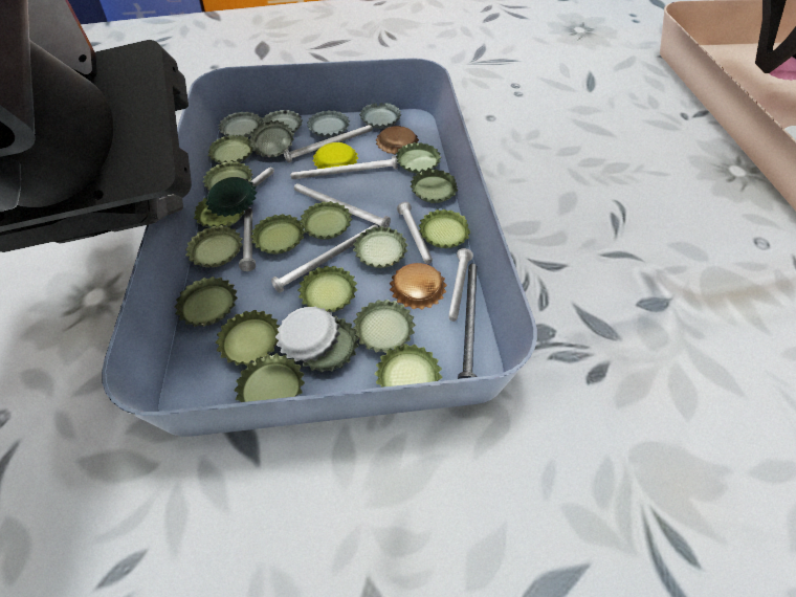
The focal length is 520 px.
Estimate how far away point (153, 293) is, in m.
0.26
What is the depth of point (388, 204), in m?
0.34
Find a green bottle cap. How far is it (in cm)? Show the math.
Position in the image: (315, 289)
Edges: (302, 280), (353, 294)
Size in pixels = √((353 − 302)² + (294 − 280)²) = 53 px
Real size ≈ 2.9 cm
Distance from the camera = focal length × real size ÷ size in pixels = 520 × 2.9 ÷ 53 = 28.5 cm
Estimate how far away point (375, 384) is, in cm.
25.3
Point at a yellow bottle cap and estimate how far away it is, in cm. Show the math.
Position in the image: (325, 156)
Edges: (314, 157), (355, 151)
Size in pixels = √((355 − 314)² + (157 − 151)²) = 41 px
Real size ≈ 2.9 cm
Distance from the camera = focal length × real size ÷ size in pixels = 520 × 2.9 ÷ 41 = 36.8 cm
